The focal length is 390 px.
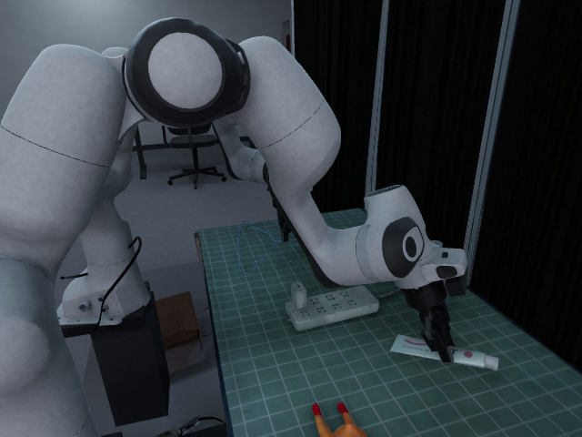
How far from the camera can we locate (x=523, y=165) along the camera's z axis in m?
1.060

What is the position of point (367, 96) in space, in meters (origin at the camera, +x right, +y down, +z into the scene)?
(0.331, -0.528, 1.669)

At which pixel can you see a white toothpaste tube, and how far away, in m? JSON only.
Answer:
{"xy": [401, 344], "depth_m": 0.771}

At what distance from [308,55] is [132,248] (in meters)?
1.425

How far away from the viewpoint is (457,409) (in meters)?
0.707

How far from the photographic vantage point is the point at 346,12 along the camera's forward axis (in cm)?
165.8

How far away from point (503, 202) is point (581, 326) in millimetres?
379

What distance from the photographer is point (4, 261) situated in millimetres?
424

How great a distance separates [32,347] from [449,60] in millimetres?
1329

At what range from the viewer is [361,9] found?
1.583 metres

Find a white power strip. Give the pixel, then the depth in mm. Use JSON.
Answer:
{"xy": [323, 314], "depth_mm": 930}

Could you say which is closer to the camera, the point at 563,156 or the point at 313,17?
the point at 563,156

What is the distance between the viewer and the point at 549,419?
683 millimetres

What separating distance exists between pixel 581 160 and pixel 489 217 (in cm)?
34.1

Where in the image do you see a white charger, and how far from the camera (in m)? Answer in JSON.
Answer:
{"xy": [297, 292], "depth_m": 0.935}

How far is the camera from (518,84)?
1042mm

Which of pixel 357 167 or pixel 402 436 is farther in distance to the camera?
pixel 357 167

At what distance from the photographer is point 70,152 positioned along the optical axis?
38.5 centimetres

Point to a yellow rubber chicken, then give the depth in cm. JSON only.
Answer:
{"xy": [323, 429], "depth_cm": 64.6}

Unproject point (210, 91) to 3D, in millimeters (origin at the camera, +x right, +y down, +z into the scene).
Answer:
(-77, -121, 370)

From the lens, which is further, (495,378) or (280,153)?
(495,378)
